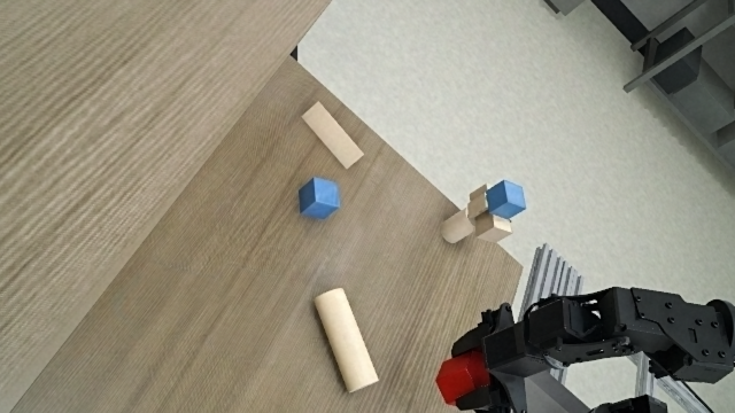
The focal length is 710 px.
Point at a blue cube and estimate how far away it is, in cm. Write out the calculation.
Position in the image: (505, 202)
Edge pixels: (502, 180), (509, 219)
Size in the image = sqrt((509 - 502)^2 + (219 - 180)^2) = 40 px
Actual size: about 4.7 cm
Depth = focal length * actual size / size in the image = 710 * 4.7 / 40 = 83.4 cm
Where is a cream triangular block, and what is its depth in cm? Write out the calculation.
Position in the image: (345, 148)
Edge pixels: (309, 108), (355, 161)
Size in the image = sqrt((355 - 309)^2 + (161 - 108)^2) = 70 px
Actual size: about 7.9 cm
Depth = focal length * actual size / size in the image = 710 * 7.9 / 70 = 80.1 cm
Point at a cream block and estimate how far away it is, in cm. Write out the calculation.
Position in the image: (478, 197)
Edge pixels: (474, 190), (500, 240)
Size in the image = sqrt((500 - 474)^2 + (240 - 190)^2) = 56 px
Actual size: about 6.7 cm
Depth = focal length * actual size / size in the image = 710 * 6.7 / 56 = 84.9 cm
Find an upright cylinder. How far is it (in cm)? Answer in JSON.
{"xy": [454, 232], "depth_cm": 84.7}
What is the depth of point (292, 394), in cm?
63.7
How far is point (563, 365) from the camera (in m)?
0.541
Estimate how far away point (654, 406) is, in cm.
72.5
